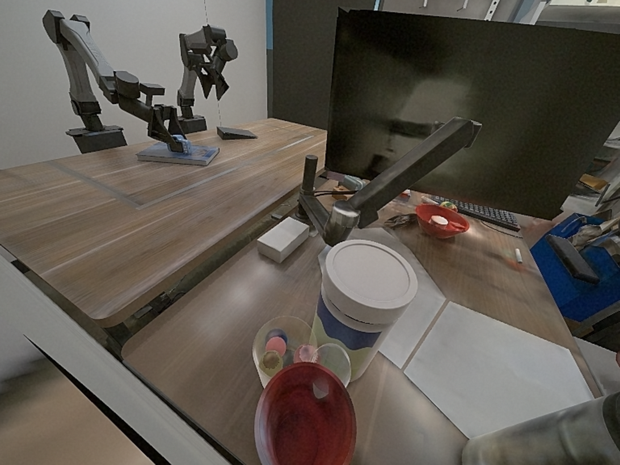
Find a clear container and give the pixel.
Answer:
[327,357]

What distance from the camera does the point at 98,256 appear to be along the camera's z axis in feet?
1.371

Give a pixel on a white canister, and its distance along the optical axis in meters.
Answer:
(349, 285), 0.237 meters

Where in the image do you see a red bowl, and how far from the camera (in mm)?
(433, 219), 719 mm

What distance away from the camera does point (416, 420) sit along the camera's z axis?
1.042 feet

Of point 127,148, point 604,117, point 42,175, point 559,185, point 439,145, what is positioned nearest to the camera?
point 439,145

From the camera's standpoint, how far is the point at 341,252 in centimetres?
27.9

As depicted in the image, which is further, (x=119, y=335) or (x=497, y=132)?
(x=119, y=335)

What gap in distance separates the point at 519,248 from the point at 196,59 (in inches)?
63.27

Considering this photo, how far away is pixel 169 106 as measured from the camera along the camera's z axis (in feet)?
2.563

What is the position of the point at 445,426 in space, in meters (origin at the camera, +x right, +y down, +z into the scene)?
(0.199, 0.286, 0.315)

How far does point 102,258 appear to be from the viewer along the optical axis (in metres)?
0.414

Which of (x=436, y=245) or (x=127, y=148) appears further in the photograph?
(x=127, y=148)

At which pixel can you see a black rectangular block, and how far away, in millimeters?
[232,136], 1139 millimeters

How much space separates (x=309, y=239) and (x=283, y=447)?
1.426 ft

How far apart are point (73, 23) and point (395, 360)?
1319mm

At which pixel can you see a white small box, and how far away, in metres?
[276,250], 0.515 metres

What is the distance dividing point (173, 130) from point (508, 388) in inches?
46.45

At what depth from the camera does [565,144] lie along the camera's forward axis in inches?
17.08

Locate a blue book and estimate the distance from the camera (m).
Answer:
[197, 157], 0.808 m

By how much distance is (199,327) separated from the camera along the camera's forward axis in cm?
39.2

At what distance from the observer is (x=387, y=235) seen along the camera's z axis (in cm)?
67.9

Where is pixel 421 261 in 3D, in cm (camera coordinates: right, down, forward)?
(31.0, 8.2, 59.8)
